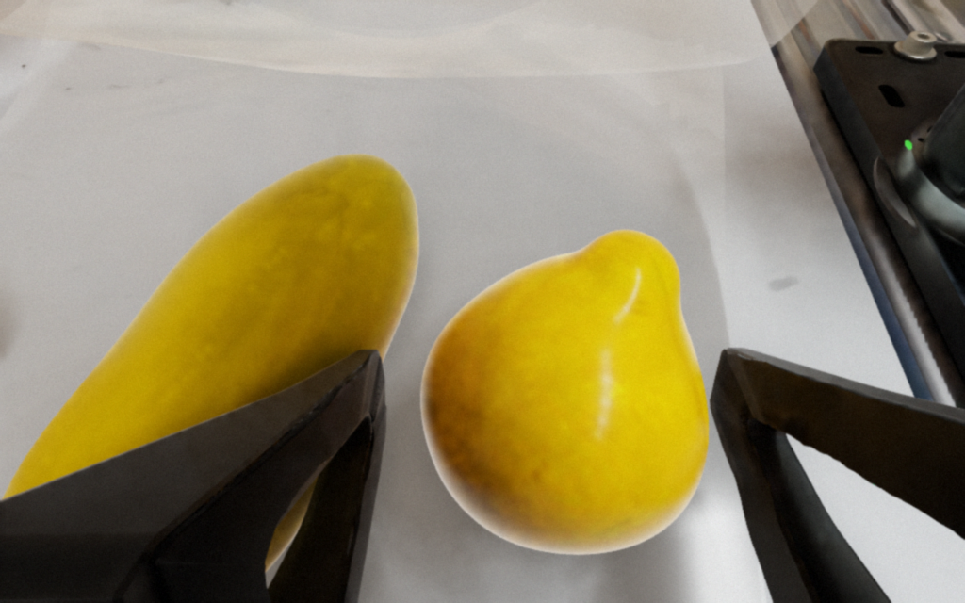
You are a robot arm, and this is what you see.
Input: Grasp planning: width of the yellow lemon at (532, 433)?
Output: About 4.7cm
